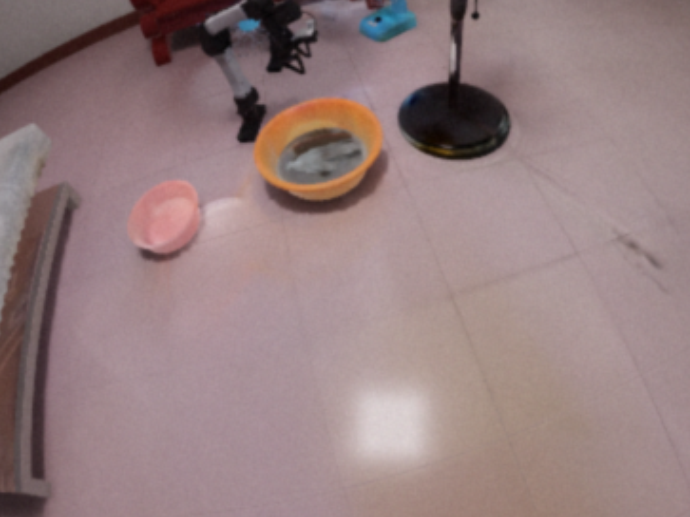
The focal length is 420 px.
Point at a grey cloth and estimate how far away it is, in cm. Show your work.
Position in the image: (324, 158)
Opposite edges: (285, 170), (361, 148)
Apparent span = sqrt((361 - 285)^2 + (170 - 148)^2) = 79 px
Physical span: about 26.0 cm
Depth = focal length * physical span / apparent span = 420 * 26.0 / 79 = 138.2 cm
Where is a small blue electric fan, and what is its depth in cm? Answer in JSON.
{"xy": [392, 16], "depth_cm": 186.8}
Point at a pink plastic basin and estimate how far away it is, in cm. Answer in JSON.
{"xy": [177, 219], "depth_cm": 130.2}
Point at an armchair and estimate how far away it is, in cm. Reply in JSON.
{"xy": [181, 2], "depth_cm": 171.7}
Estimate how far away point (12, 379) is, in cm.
85.7
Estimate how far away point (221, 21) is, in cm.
112.2
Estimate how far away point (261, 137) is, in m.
1.31
